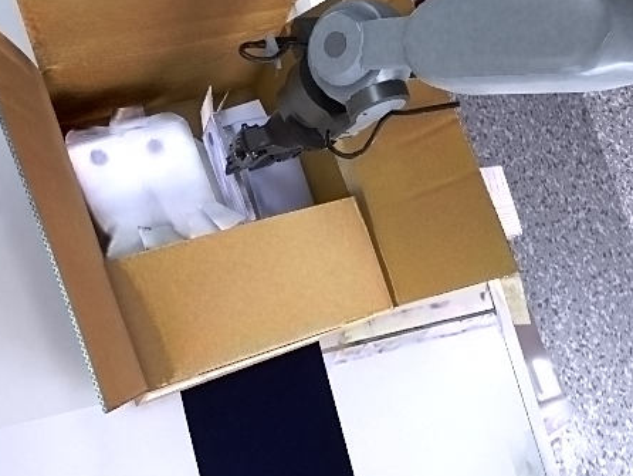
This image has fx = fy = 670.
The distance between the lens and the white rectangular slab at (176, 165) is 80 cm.
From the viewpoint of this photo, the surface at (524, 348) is 166 cm away.
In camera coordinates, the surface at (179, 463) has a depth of 81 cm.
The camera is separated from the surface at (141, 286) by 69 cm.
